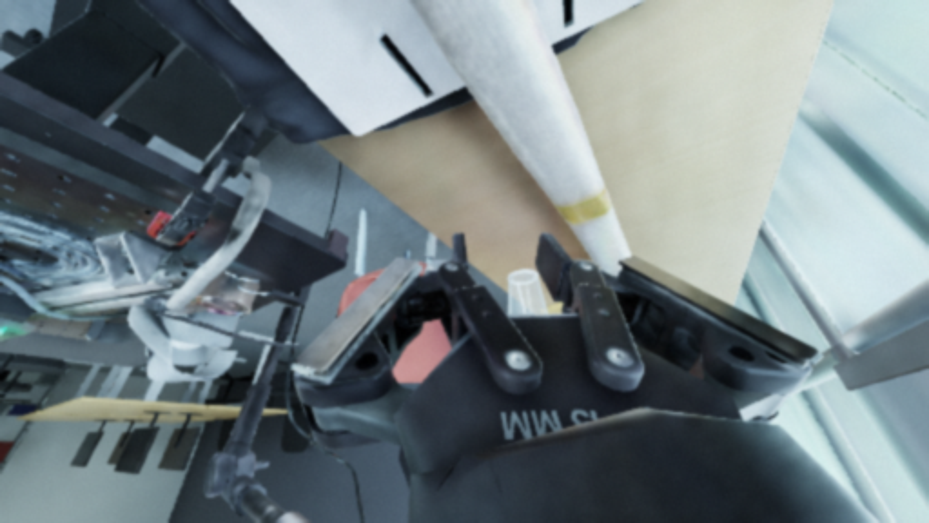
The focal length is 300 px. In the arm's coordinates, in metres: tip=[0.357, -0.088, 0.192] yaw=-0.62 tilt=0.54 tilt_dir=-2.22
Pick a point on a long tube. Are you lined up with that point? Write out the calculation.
Long tube: pixel (512, 64)
Spot straight below the gripper: (488, 111)
Error right in the image ≈ 0.012 m
Error up in the image ≈ 0.039 m
Image right, in the arm's axes = (cos(yaw), sin(yaw)) = (cos(-0.62), sin(-0.62)) = (0.814, -0.581)
Image up, in the arm's axes = (-sin(yaw), cos(yaw)) = (0.581, 0.814)
Move = error right * image right + error up * image up = 0.012 * (0.814, -0.581) + 0.039 * (0.581, 0.814) = (0.032, 0.025) m
New position = tip + move = (0.357, -0.088) + (0.032, 0.025) = (0.389, -0.063) m
Length of the move = sqrt(0.032^2 + 0.025^2) = 0.041 m
Lined up (within 0.02 m)? 0.041 >= 0.02, so no
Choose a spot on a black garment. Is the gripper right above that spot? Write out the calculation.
Black garment: pixel (234, 59)
Spot straight below the gripper: (488, 111)
Error right in the image ≈ -0.217 m
Error up in the image ≈ 0.004 m
Image right, in the arm's axes = (cos(yaw), sin(yaw)) = (cos(-0.62), sin(-0.62)) = (0.814, -0.581)
Image up, in the arm's axes = (-sin(yaw), cos(yaw)) = (0.581, 0.814)
Move = error right * image right + error up * image up = -0.217 * (0.814, -0.581) + 0.004 * (0.581, 0.814) = (-0.174, 0.129) m
New position = tip + move = (0.357, -0.088) + (-0.174, 0.129) = (0.183, 0.041) m
Length of the move = sqrt((-0.174)^2 + 0.129^2) = 0.217 m
Lined up (within 0.02 m)? 0.217 >= 0.02, so no
